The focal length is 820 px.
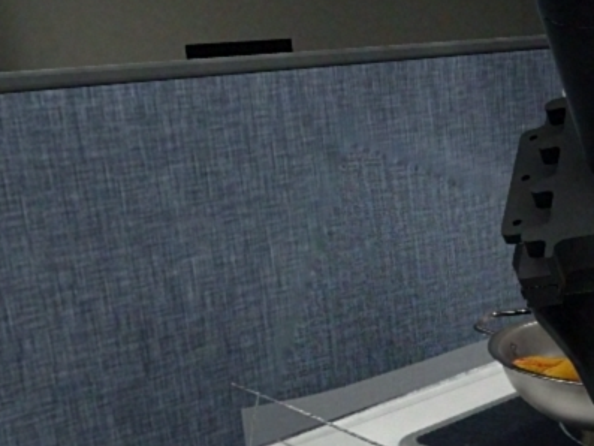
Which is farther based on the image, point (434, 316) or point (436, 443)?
point (434, 316)

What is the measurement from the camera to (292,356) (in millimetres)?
497

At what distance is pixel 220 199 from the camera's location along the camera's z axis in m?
0.466

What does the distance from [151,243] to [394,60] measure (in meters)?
0.202

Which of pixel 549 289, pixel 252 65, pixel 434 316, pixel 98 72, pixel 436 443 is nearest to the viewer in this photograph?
pixel 549 289

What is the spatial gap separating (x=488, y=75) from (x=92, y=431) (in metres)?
0.358

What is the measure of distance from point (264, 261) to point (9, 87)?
0.560 feet

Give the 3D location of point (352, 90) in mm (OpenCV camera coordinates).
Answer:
(34, -81, 515)

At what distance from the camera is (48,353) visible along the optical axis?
0.412 metres

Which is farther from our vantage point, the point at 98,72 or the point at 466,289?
the point at 466,289

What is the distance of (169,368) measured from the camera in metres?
0.451

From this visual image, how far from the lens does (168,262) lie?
44.9cm

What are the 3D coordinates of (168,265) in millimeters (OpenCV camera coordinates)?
(-71, 24, 449)

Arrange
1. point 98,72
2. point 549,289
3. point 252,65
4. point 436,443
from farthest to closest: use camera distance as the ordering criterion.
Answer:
point 252,65 > point 98,72 > point 436,443 > point 549,289

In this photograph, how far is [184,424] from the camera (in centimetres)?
45.7

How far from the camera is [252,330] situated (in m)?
0.480

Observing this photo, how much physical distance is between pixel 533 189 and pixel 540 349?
160 millimetres

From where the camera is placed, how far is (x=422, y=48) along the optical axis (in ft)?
1.784

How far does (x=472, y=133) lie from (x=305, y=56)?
147 mm

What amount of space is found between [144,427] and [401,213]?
0.218 metres

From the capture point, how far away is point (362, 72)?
0.519 metres

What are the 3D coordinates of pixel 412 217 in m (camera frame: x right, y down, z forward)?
(0.076, -0.003, 0.547)

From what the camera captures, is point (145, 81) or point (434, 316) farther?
point (434, 316)
